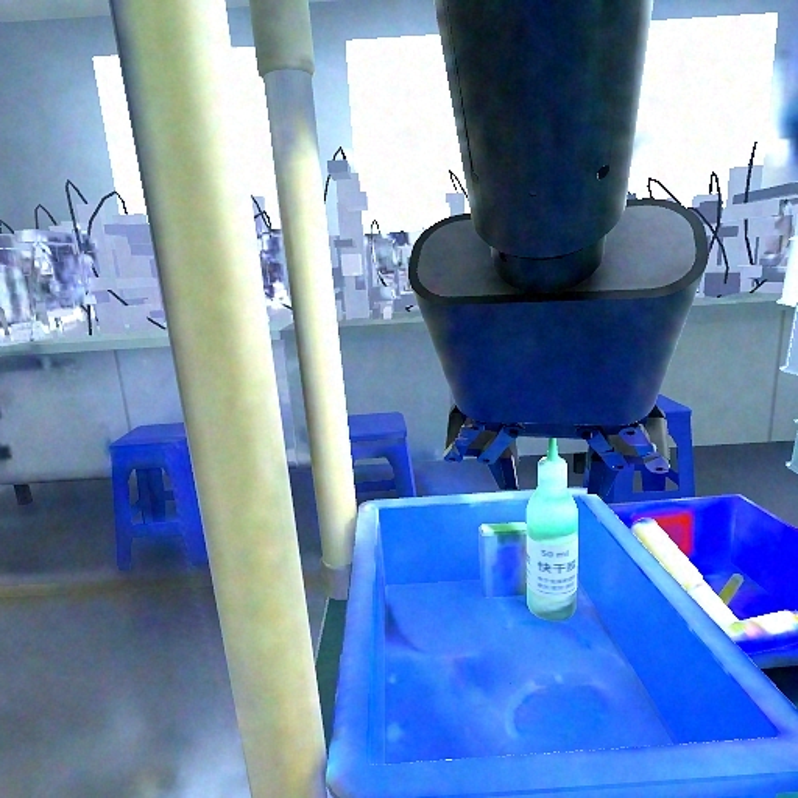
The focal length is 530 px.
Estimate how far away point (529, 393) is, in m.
0.228
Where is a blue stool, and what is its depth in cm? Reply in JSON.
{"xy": [137, 454], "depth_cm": 188.1}
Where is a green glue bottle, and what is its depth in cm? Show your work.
Location: (550, 524)
Endpoints: (526, 554), (578, 554)
Apparent size = 578 − 526 = 52 px
True size ≈ 3.5 cm
Distance from the camera = focal length × true size / apparent size = 530 × 3.5 / 52 = 35.7 cm
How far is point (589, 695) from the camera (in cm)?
31.2
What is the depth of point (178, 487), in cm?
190.2
